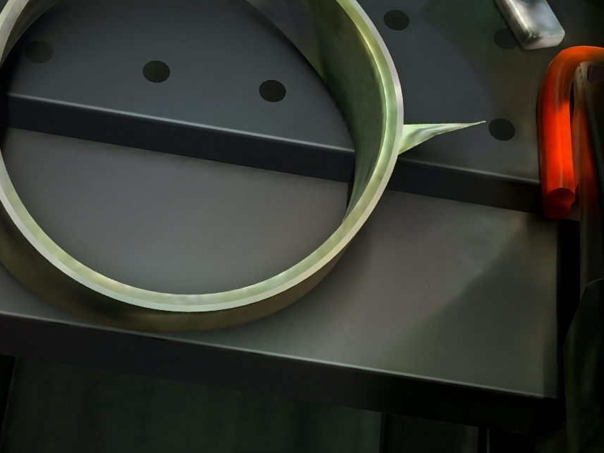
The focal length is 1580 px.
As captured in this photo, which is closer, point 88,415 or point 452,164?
point 452,164

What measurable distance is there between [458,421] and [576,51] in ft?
0.278

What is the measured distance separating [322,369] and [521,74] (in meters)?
0.082

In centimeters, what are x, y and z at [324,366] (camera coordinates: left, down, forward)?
(-0.5, 2.9, 32.4)

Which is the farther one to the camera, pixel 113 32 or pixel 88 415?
pixel 88 415

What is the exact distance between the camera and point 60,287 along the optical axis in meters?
0.308

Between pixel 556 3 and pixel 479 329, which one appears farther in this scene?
pixel 556 3

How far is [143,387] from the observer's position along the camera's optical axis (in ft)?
4.065

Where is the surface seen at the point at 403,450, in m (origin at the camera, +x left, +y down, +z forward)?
(-0.072, 0.160, 1.132)

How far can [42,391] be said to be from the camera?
1.226 meters

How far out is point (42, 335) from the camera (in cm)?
32.5

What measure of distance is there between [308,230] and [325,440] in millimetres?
913

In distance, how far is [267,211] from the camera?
1.118ft

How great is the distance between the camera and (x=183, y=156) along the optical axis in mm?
345

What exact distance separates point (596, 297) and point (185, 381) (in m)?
0.093

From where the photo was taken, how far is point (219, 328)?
323 millimetres

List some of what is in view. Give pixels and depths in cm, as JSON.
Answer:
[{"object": "round tape roll", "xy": [350, 52], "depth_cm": 32.5}]

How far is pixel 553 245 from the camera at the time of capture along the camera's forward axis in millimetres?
346
